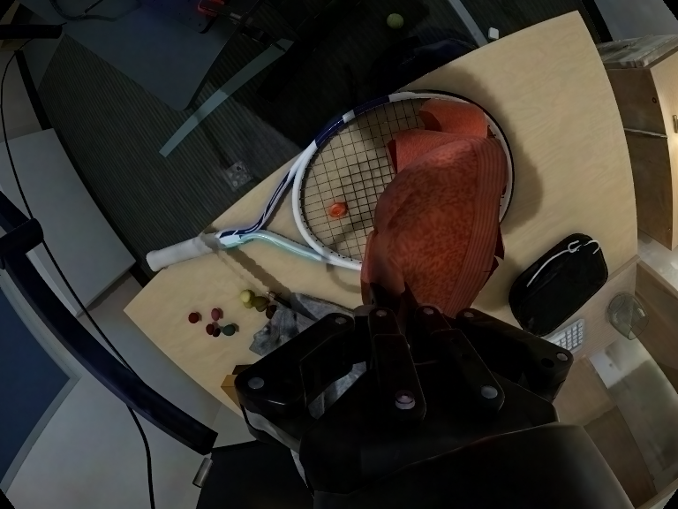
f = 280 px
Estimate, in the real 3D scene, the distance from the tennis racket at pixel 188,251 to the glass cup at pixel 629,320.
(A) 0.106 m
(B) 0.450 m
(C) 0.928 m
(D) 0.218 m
C
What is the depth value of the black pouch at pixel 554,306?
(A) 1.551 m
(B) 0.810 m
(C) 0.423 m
C
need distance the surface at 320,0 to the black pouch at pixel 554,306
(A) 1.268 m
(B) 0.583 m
A
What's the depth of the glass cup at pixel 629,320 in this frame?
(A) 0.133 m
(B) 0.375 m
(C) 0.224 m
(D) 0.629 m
B
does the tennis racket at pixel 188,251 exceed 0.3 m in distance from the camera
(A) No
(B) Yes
B
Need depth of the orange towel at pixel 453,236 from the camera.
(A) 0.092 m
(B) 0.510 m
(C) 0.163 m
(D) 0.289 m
C
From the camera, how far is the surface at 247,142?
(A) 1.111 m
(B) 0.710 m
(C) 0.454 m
A
